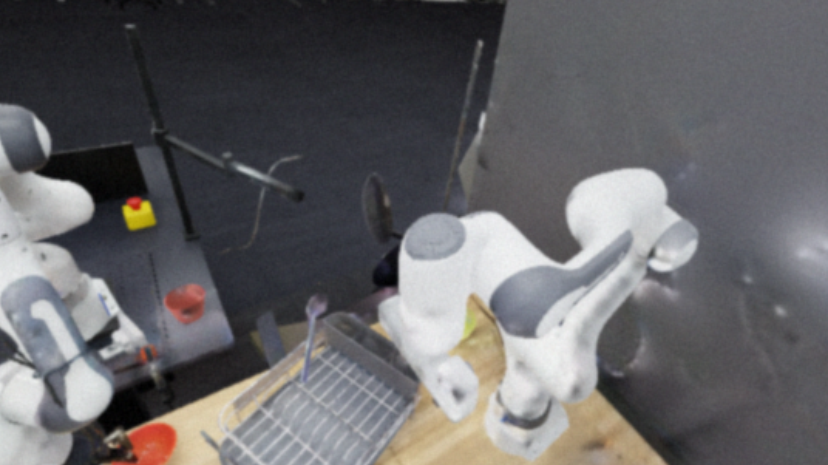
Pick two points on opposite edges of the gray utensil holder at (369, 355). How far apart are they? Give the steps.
True size: about 10.0 cm
Opposite edges: (362, 367), (383, 336)
Size in the image = sqrt((383 - 362)^2 + (367 - 336)^2) = 37 px
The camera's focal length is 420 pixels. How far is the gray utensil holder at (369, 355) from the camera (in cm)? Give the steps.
Distance from the camera = focal length * true size / size in the image = 420 * 10.0 / 37 = 113.5 cm
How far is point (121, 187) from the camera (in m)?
1.510
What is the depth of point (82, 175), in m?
1.399
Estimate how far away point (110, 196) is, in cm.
151.5
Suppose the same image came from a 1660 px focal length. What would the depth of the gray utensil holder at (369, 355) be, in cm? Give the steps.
Distance from the camera = focal length * true size / size in the image = 1660 * 10.0 / 37 = 448.6 cm
